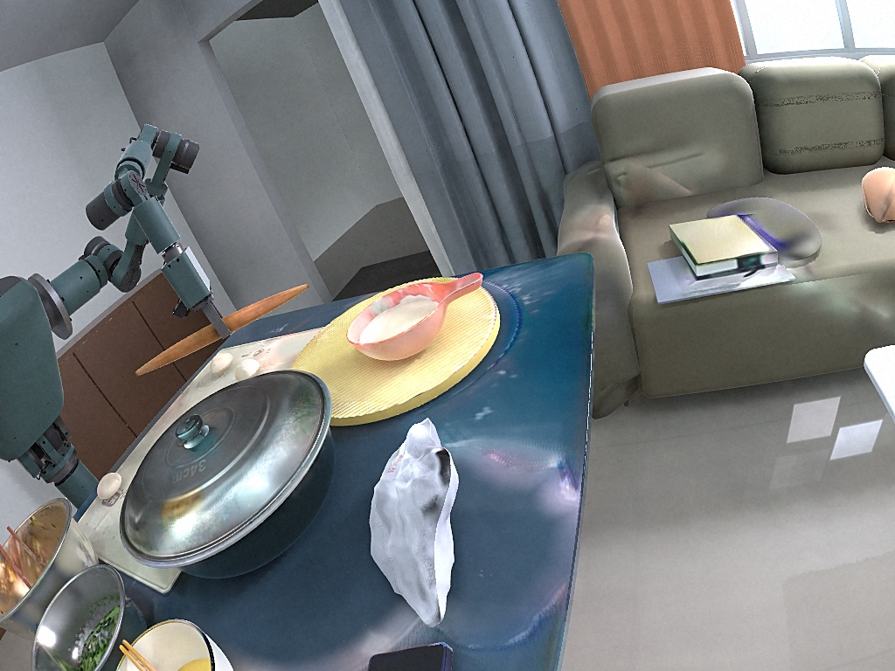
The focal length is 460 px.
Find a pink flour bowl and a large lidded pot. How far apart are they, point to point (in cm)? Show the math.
Pink flour bowl: pixel (408, 320), depth: about 73.0 cm
Large lidded pot: pixel (269, 536), depth: about 42.7 cm
Difference across the image: about 26.9 cm
Depth difference = 73.0 - 42.7 = 30.3 cm
Distance = sqrt(difference across the image^2 + depth difference^2) = sqrt(26.9^2 + 30.3^2) = 40.5 cm
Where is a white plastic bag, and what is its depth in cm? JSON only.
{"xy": [399, 536], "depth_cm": 38.4}
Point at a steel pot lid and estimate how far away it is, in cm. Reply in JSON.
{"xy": [206, 466], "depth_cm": 44.3}
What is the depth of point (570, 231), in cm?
149.3
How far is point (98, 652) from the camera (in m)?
0.376
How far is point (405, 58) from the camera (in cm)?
195.7
